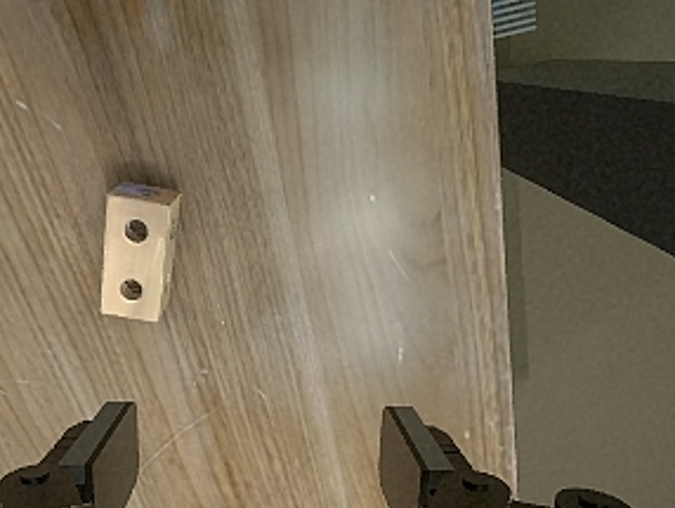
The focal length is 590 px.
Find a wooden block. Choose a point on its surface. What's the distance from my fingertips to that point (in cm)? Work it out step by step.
Where the fingertips would meet: pixel (259, 442), depth ≈ 15.0 cm
Wooden block: pixel (147, 279), depth ≈ 29.2 cm
Forward = object depth − fingertip depth = 29.2 − 15.0 = 14.2 cm
Right of the fingertips ≈ -5.9 cm
Down from the fingertips ≈ -5.2 cm
Straight-line distance = √(forward² + right² + down²) = √(14.2² + (-5.9)² + (-5.2)²) = 16.2 cm
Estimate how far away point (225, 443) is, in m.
0.368
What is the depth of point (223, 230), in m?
0.312
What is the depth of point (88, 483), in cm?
11.3
